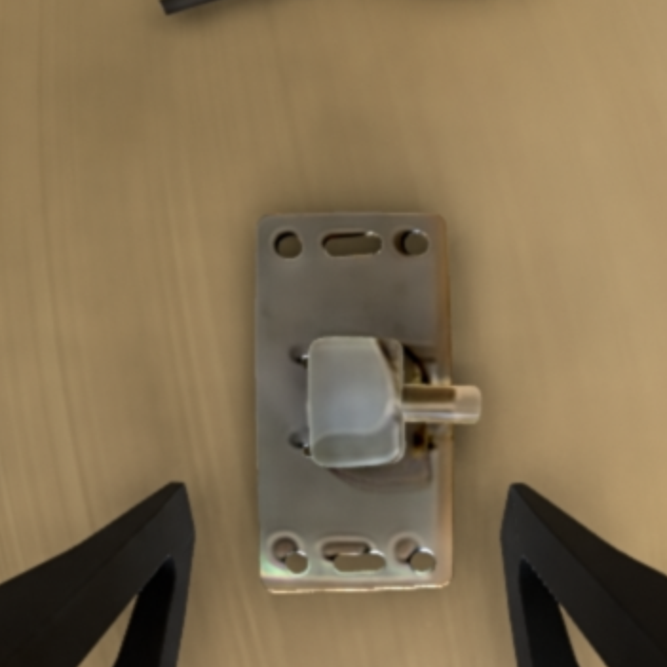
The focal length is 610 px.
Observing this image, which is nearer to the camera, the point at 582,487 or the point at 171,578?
the point at 171,578

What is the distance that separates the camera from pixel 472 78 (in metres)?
0.133

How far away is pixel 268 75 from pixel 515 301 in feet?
0.252

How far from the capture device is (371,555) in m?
0.120

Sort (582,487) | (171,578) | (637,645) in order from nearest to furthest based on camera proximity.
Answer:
(637,645) < (171,578) < (582,487)

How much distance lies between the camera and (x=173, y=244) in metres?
0.130

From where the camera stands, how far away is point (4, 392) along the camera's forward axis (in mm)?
128

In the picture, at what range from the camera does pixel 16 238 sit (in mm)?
132

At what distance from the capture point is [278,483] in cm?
11.8

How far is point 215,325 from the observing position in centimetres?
12.8

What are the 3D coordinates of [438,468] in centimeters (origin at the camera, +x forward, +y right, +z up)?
(11.7, 2.1, -2.7)

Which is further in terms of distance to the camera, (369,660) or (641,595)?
(369,660)

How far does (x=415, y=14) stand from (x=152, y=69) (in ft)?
0.214

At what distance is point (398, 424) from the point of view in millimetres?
109

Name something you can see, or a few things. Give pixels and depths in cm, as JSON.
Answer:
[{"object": "metal plate", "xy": [388, 502], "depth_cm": 11.7}]

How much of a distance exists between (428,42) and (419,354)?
7.6cm

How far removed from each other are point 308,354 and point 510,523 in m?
0.050

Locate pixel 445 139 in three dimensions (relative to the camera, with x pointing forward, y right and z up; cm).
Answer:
(13.1, 2.5, 4.4)
